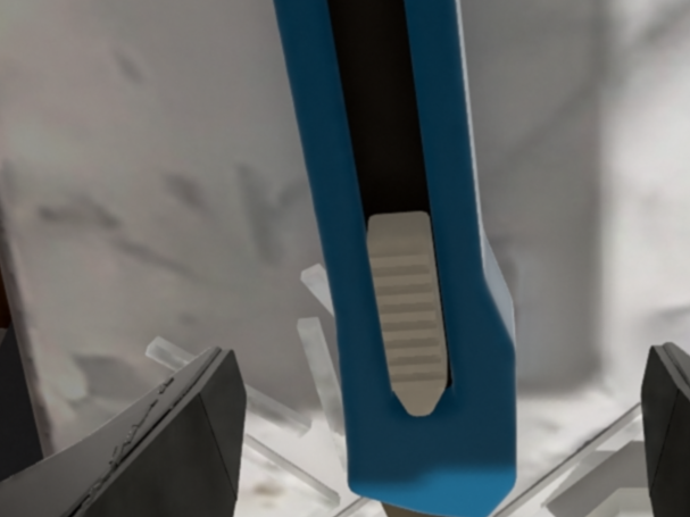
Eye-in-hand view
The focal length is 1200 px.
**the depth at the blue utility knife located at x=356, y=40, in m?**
~0.140 m.

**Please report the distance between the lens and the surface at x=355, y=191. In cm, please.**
~15.1 cm.

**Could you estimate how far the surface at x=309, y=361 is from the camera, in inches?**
~7.4 in.

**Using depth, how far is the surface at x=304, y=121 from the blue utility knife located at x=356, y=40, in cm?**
~1.1 cm.

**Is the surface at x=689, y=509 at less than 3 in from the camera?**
No.

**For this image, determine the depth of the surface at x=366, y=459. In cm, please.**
~18.1 cm.

